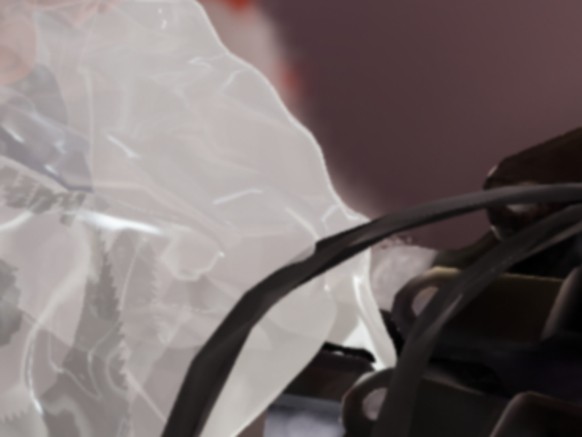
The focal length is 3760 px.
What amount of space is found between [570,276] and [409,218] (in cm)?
2.9

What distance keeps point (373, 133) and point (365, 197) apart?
10 millimetres

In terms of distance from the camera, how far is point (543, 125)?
22.43 inches

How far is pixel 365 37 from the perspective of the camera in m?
0.58

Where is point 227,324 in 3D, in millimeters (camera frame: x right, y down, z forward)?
(-7, 12, 443)

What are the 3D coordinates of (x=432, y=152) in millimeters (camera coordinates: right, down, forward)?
(22, -10, 572)

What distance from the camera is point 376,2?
57.8cm

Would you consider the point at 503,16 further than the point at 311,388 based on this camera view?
Yes

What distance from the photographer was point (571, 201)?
49.4 cm

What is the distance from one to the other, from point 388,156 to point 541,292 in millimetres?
90

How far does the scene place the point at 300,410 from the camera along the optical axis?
50.0 cm

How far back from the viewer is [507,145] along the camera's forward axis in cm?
57.0

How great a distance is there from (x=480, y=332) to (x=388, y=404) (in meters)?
0.05

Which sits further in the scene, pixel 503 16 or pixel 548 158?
pixel 503 16

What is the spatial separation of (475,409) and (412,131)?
0.332ft

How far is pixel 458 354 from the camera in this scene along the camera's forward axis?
490 mm

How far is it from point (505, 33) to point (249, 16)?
0.131 feet

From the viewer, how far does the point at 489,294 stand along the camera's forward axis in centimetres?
49.0

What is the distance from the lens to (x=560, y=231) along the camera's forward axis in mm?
480

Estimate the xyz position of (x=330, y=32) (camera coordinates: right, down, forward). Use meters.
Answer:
(0.006, -0.029, 0.578)
